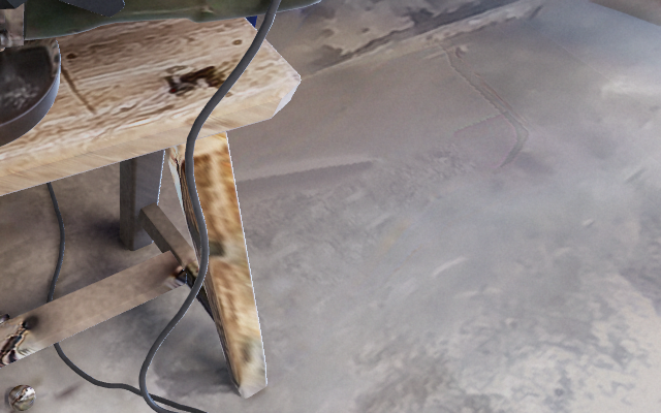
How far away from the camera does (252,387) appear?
0.878 m

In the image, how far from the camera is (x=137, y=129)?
53.4cm

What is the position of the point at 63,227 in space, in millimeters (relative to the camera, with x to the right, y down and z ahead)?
(-331, 26, 960)

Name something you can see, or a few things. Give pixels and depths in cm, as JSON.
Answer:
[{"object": "black power cord", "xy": [218, 94], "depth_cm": 46.9}, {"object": "small metal knob", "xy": [20, 396], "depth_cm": 81.2}]

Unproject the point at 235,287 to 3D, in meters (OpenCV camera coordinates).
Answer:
(-0.090, 0.077, 0.735)

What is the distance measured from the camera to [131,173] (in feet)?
2.606

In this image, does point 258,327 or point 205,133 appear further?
point 258,327

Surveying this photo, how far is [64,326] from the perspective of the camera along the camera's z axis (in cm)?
76.6

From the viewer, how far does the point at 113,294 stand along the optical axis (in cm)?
79.9

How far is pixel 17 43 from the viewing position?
1.306ft

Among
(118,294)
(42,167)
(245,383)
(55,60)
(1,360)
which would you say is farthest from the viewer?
(245,383)

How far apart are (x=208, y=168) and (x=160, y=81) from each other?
0.268 feet

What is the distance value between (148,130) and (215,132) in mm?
64

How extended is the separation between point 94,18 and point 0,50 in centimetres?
5.0

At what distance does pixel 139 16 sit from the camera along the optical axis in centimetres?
42.6

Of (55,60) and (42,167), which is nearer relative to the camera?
(55,60)

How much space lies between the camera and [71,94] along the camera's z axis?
1.761ft

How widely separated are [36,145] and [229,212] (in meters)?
0.196
